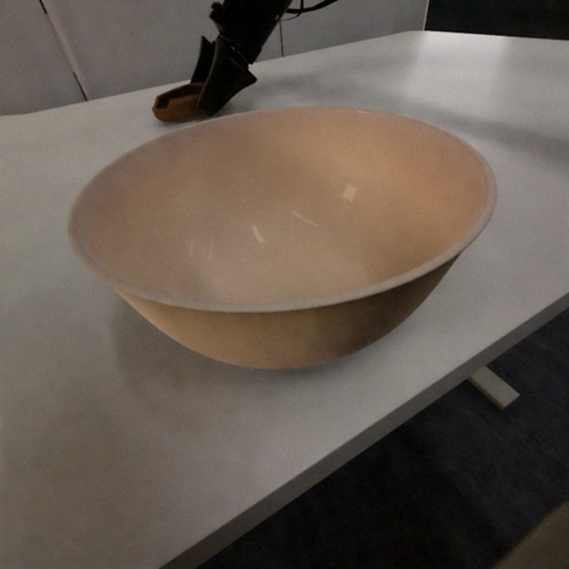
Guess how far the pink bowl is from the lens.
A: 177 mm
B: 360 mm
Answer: A
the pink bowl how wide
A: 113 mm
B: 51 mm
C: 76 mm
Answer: A
